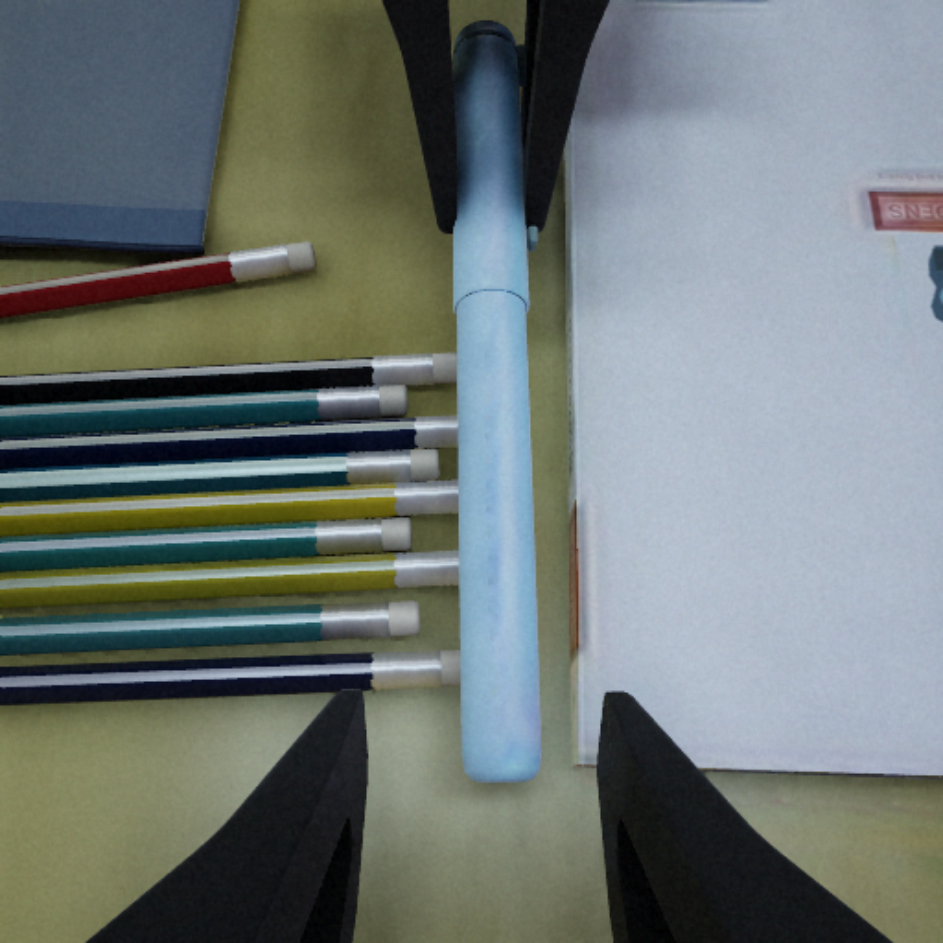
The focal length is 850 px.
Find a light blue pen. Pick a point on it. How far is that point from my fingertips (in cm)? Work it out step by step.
Where the fingertips would meet: at (482, 727), depth ≈ 10.8 cm
Light blue pen: at (500, 479), depth ≈ 13.4 cm
Ahead = object depth - fingertip depth = 13.4 - 10.8 = 2.6 cm
Right of the fingertips ≈ 0.3 cm
Down from the fingertips ≈ -3.1 cm
Total distance = √(ahead² + right² + down²) = √(2.6² + 0.3² + (-3.1)²) = 4.1 cm
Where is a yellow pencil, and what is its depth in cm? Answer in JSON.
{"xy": [205, 503], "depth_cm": 17.2}
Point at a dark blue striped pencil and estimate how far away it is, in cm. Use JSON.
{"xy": [65, 676], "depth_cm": 15.9}
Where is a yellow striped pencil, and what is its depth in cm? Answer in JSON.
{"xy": [361, 579], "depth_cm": 16.8}
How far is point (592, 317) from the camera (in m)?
0.18
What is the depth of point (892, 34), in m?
0.21
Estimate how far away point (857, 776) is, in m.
0.16
